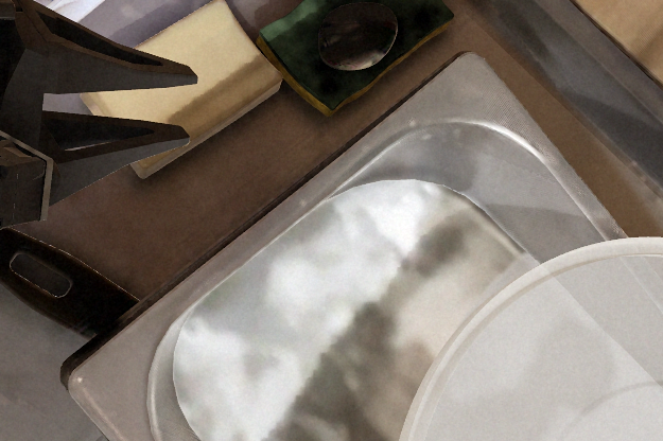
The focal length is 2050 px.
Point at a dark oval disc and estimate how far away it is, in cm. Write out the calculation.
Pixel: (343, 49)
Opposite edges: (318, 36), (395, 36)
Apparent size = 395 - 318 = 77 px
True size ≈ 4.5 cm
Distance from the camera = focal length · true size / apparent size = 2050 · 4.5 / 77 = 119.8 cm
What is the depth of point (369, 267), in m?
1.096
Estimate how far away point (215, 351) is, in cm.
106.1
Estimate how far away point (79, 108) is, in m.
1.158
